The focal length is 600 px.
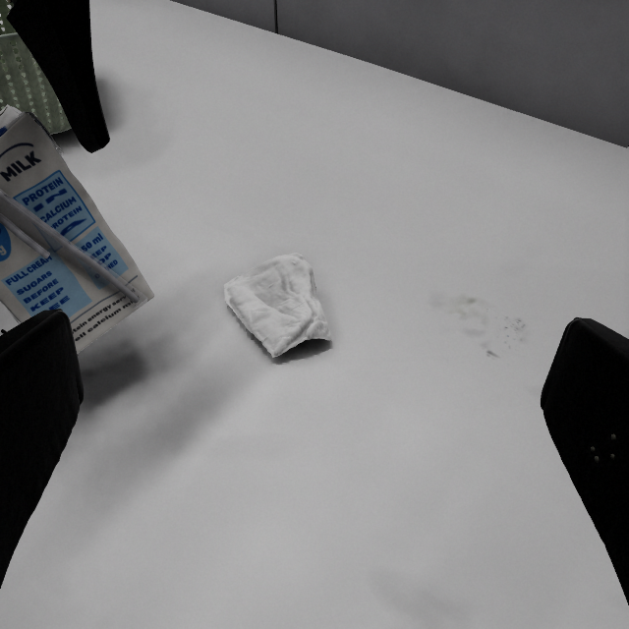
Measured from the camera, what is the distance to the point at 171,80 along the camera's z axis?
60.2 centimetres

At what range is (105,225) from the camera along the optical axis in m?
0.309

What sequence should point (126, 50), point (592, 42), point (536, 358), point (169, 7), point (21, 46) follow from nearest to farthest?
1. point (536, 358)
2. point (21, 46)
3. point (592, 42)
4. point (126, 50)
5. point (169, 7)

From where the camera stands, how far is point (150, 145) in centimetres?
52.1

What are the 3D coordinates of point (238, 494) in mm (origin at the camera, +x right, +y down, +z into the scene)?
(-39, 92, 306)

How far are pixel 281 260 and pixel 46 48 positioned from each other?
0.178 metres

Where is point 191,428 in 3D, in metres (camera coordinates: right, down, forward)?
(-0.068, 0.063, 0.332)

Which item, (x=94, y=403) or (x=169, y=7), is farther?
(x=169, y=7)

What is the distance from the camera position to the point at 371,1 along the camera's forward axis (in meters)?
0.591

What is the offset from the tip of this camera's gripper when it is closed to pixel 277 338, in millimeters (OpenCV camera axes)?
(-23, 7, 243)

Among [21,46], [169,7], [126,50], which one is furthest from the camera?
[169,7]

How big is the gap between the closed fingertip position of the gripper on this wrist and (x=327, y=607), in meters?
0.196

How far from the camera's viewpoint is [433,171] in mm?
503

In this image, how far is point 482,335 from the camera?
1.253ft

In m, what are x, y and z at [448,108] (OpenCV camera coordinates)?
(0.128, -0.196, 0.575)

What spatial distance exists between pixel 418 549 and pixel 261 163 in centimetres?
33.7

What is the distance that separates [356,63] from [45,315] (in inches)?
23.46

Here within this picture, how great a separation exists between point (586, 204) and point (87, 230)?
1.227 feet

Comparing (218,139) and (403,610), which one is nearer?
(403,610)

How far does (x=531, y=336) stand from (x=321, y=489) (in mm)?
170

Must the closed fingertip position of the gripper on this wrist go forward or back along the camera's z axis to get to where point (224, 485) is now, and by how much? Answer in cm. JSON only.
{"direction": "forward", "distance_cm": 19.0}

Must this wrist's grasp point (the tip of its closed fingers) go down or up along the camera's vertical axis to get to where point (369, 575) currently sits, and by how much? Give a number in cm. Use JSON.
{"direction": "down", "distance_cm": 11.4}

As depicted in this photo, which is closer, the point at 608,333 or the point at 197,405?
the point at 608,333

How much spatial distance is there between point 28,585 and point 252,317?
18.3cm

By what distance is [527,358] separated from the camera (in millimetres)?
370

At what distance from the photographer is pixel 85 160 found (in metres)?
0.504

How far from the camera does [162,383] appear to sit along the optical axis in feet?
1.155
